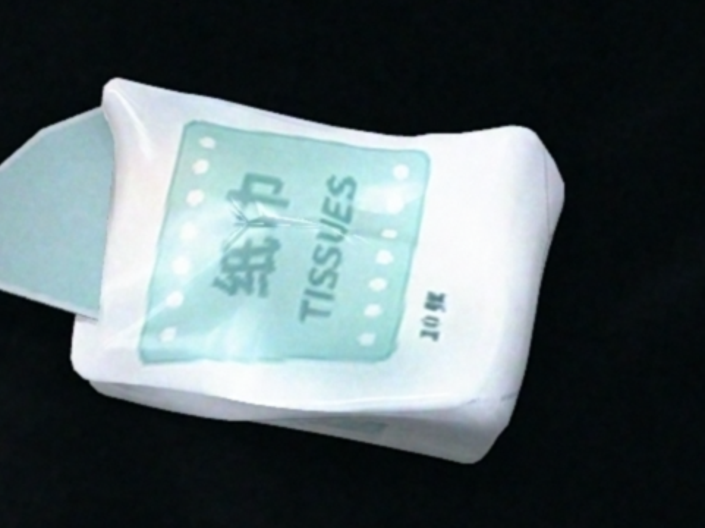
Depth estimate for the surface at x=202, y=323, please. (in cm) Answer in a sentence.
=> Its depth is about 48.6 centimetres.
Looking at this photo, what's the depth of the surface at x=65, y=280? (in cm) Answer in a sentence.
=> The camera is 49.5 centimetres from the surface at x=65, y=280.
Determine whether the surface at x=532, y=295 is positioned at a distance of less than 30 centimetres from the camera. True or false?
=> false
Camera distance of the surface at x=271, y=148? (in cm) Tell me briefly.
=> About 50.1 centimetres.
